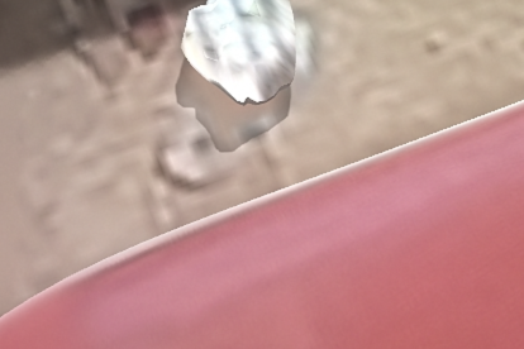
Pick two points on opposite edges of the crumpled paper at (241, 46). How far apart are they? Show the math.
Physical size ≈ 7.0 cm
Edge pixels: (202, 74), (292, 10)
Size in the image = √((292 − 202)² + (74 − 10)²) = 110 px
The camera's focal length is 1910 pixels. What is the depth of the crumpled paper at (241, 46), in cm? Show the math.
Depth = focal length × physical size ÷ size in the image = 1910 × 7.0 ÷ 110 = 121.5 cm
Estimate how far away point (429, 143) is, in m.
1.116
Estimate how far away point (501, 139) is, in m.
1.107
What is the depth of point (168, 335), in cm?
103.7
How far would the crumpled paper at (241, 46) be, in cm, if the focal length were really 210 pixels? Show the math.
Depth = focal length × physical size ÷ size in the image = 210 × 7.0 ÷ 110 = 13.4 cm
